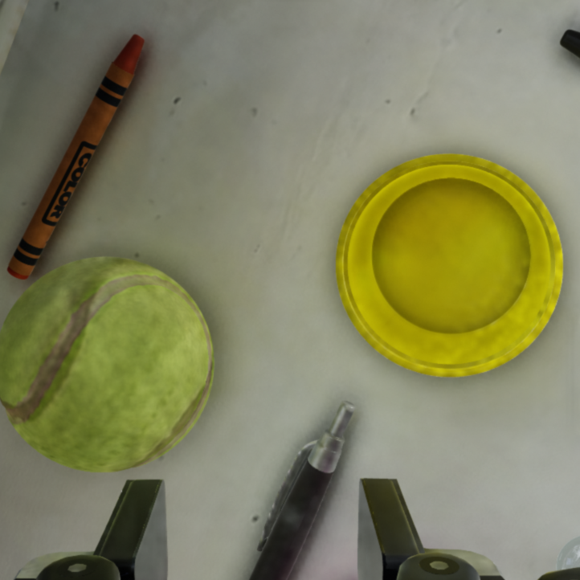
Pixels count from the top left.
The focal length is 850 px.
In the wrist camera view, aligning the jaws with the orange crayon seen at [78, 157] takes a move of 6 centimetres to the left and 7 centimetres up.
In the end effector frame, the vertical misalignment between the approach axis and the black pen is 5 centimetres down.
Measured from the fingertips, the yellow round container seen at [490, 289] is 11 centimetres away.
